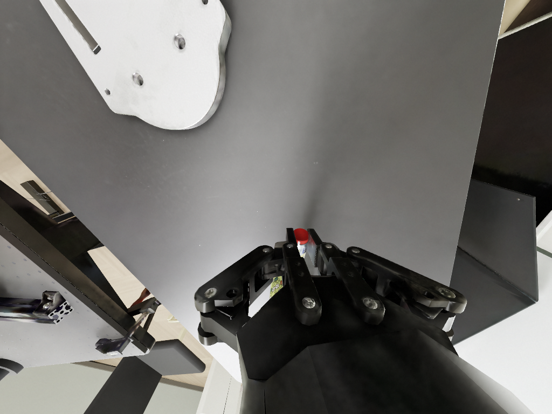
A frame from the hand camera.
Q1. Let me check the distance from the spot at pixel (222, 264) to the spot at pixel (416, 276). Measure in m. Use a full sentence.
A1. The distance from the spot at pixel (222, 264) to the spot at pixel (416, 276) is 0.347 metres.

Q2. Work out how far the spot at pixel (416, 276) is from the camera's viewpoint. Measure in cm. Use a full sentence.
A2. The camera sees the spot at pixel (416, 276) at a depth of 9.2 centimetres.

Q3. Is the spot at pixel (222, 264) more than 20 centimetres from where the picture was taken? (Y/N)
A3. Y

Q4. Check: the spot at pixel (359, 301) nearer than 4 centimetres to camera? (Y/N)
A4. N

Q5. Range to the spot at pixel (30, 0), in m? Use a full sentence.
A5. Relative to the camera, the spot at pixel (30, 0) sits at a depth of 0.187 metres.

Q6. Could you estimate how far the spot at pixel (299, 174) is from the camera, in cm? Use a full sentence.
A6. Along the camera's viewing axis, the spot at pixel (299, 174) is 26.0 centimetres out.

